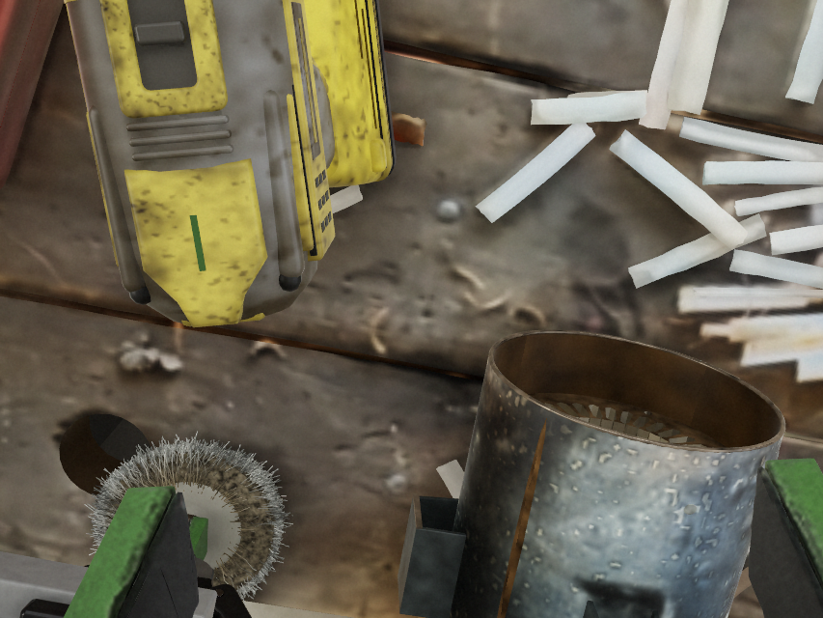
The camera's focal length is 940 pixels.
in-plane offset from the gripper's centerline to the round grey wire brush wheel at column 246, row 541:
left by 119mm / down by 234mm
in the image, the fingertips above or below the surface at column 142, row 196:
below
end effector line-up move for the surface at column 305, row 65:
left by 42mm / up by 43mm
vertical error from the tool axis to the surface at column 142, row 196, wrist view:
up by 19mm
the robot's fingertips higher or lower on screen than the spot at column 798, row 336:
lower
